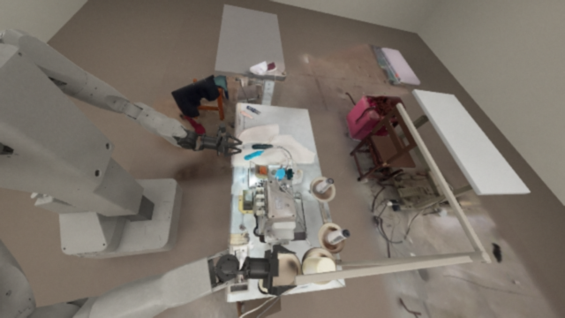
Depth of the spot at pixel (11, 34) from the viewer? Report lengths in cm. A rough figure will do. 52 cm
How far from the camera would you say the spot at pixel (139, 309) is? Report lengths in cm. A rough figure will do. 45 cm
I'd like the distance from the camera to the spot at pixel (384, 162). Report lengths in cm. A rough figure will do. 171 cm
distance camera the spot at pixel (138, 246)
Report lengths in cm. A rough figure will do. 119 cm
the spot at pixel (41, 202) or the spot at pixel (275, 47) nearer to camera The spot at pixel (41, 202)
